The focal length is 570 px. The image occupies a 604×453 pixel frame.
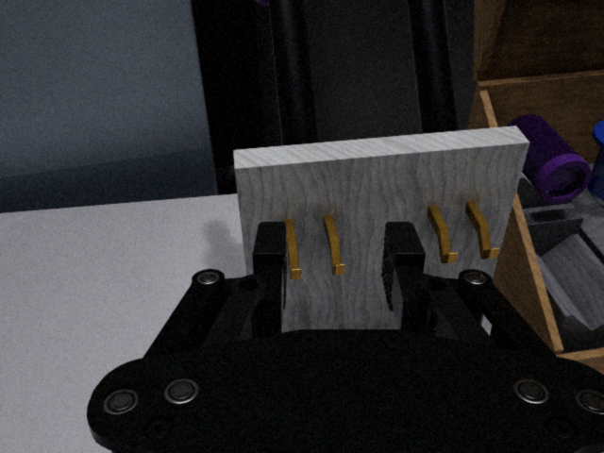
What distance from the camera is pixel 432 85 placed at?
0.26 m

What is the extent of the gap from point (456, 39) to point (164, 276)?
552mm

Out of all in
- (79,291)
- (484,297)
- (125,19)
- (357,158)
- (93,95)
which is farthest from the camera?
(93,95)

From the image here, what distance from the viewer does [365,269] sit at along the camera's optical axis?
280mm

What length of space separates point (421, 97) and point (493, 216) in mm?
65

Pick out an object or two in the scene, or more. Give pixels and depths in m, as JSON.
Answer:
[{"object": "purple hollow cylinder", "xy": [557, 168], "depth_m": 0.306}, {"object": "stick", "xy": [435, 79], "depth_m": 0.259}]

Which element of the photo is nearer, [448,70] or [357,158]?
[357,158]

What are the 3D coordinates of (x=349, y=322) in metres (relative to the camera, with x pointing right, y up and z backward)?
(0.025, -0.051, -0.304)

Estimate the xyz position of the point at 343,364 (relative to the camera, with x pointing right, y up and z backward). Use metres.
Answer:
(0.007, -0.025, -0.103)

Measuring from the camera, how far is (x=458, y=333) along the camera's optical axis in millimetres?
116

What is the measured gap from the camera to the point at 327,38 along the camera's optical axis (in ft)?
2.35

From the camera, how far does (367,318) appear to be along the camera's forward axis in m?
0.30

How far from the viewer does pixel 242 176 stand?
23.5cm

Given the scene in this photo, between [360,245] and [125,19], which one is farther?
[125,19]

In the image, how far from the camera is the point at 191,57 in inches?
20.63

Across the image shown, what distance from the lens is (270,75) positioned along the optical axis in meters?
0.74

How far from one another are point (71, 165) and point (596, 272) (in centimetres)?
47.0

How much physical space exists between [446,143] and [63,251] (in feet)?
0.93
